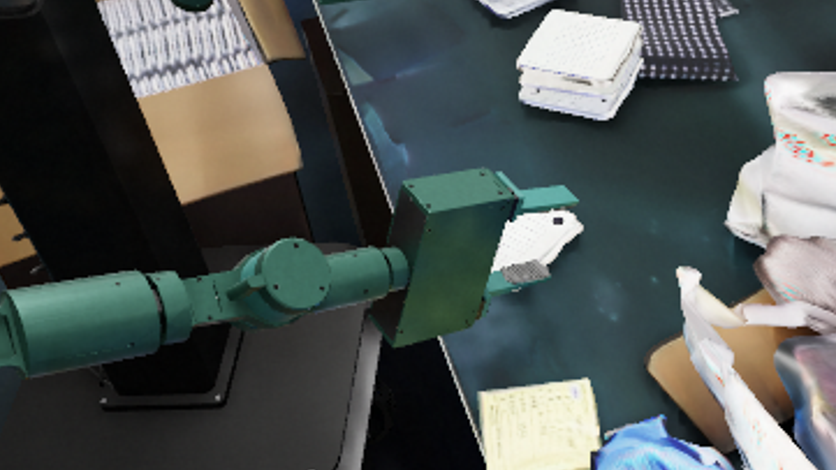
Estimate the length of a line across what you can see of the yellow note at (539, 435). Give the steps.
Real size ~ 10.6 cm
Edges: (484, 442), (599, 428)
Size in pixels = sqrt((599 - 484)**2 + (442 - 428)**2) = 116 px
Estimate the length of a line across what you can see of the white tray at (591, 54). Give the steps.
Real size ~ 12.1 cm
Edges: (533, 39), (631, 57)
Size in pixels = sqrt((631 - 533)**2 + (57 - 39)**2) = 100 px
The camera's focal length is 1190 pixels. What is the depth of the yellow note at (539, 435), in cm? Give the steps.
Distance from the camera = focal length * real size / size in pixels = 1190 * 10.6 / 116 = 108.7 cm
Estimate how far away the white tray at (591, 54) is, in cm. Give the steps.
Distance from the camera = focal length * real size / size in pixels = 1190 * 12.1 / 100 = 144.0 cm
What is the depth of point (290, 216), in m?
1.969
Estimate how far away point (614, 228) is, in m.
1.262
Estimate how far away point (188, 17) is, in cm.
192.5
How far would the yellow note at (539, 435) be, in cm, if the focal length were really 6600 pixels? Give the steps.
Distance from the camera = focal length * real size / size in pixels = 6600 * 10.6 / 116 = 603.1 cm
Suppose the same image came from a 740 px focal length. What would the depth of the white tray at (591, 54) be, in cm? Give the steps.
Distance from the camera = focal length * real size / size in pixels = 740 * 12.1 / 100 = 89.5 cm
